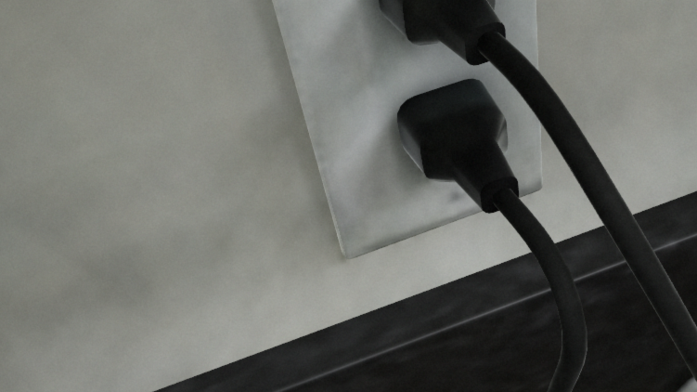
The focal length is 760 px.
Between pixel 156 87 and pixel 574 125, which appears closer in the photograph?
pixel 574 125

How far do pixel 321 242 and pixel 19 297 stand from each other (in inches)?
3.58

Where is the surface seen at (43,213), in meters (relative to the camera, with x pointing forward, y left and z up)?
(0.206, 0.083, -0.005)

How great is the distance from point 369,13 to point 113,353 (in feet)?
0.45

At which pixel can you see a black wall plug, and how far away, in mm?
[463,131], 201 mm

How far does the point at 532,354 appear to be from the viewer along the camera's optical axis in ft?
0.91

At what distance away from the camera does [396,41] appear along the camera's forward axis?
0.20 meters

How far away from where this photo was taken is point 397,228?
24.1cm

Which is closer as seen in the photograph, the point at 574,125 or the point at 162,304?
the point at 574,125

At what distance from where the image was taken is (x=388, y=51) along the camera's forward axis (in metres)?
0.20

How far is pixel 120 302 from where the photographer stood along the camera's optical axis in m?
0.23

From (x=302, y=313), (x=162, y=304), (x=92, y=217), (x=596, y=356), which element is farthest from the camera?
(x=596, y=356)

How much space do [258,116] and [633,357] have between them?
184 millimetres

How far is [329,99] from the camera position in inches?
8.09

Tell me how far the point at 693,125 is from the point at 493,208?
4.22 inches

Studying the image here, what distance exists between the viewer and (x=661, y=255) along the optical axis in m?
0.27

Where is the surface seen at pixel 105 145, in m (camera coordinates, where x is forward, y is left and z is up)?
(0.200, 0.064, 0.013)

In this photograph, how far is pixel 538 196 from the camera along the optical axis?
10.13 inches
